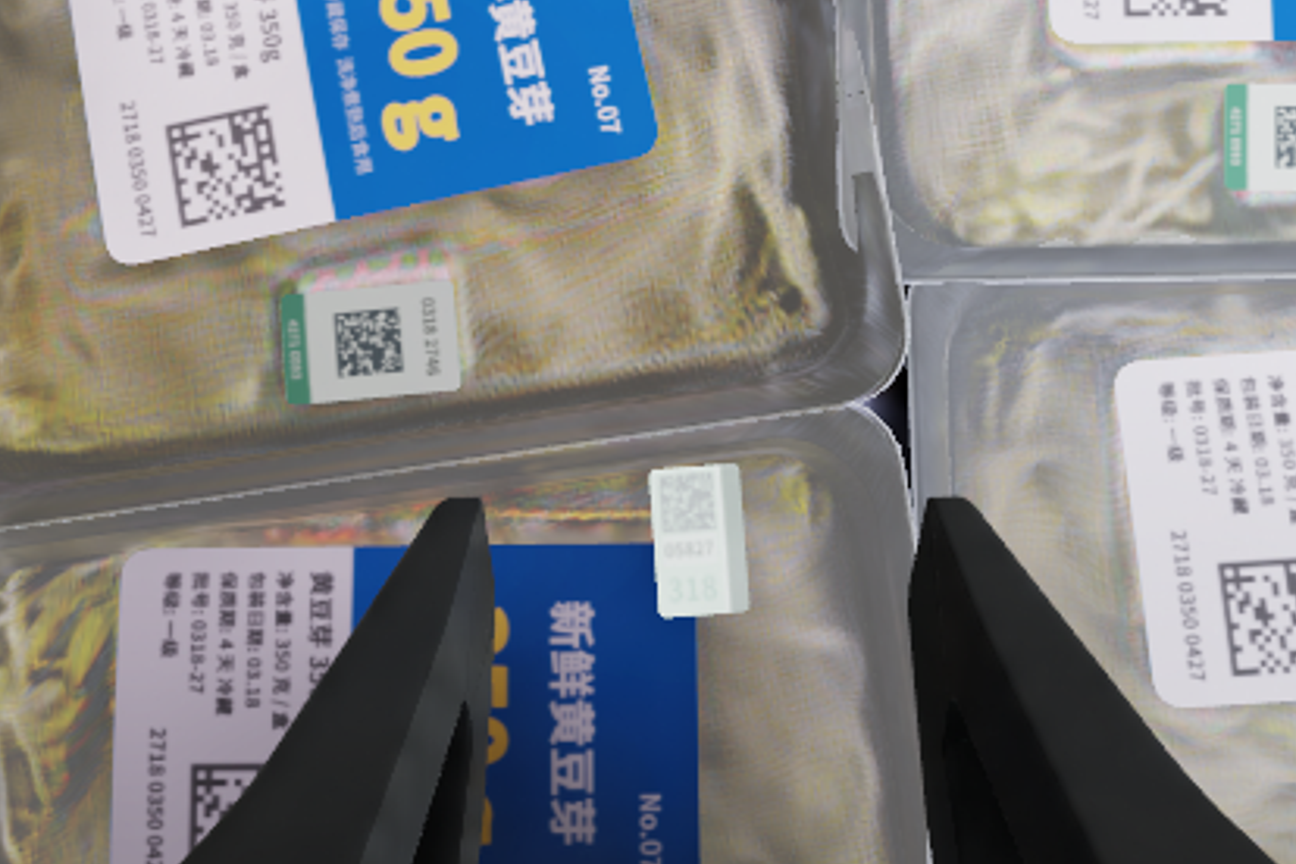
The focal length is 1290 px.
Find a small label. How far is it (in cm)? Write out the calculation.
Location: (690, 565)
Edges: (694, 466), (704, 612)
Size in the image = √((704 − 694)² + (612 − 466)²) = 146 px
Physical size ≈ 2.5 cm
Depth = focal length × physical size / size in the image = 1290 × 2.5 / 146 = 22.1 cm
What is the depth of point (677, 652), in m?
0.222
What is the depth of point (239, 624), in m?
0.223
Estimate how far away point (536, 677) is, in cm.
22.1
